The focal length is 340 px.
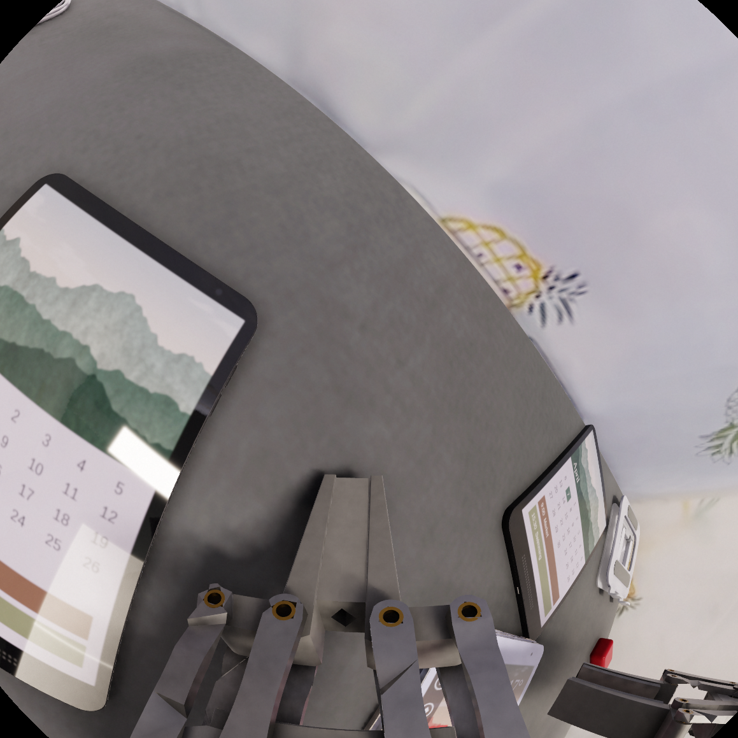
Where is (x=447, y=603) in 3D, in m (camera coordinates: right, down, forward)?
(0.044, 0.135, 0.158)

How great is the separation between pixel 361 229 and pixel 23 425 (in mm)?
188

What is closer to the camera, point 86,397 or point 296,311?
point 86,397

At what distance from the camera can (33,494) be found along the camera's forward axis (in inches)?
2.70

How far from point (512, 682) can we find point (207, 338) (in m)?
0.28

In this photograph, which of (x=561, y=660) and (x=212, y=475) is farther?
(x=561, y=660)

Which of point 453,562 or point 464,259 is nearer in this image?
point 453,562

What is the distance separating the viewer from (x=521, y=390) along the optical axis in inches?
9.38

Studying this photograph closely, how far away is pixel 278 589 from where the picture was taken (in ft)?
0.38

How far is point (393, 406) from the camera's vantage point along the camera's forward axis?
0.17 meters

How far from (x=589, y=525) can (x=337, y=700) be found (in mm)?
283

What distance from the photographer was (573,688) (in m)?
0.09

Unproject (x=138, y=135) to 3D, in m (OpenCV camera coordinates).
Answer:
(-0.120, -0.120, 0.117)

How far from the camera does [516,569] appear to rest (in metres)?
0.19

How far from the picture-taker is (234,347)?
0.407ft

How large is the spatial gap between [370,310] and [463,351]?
71mm

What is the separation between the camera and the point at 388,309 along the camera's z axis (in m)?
0.18
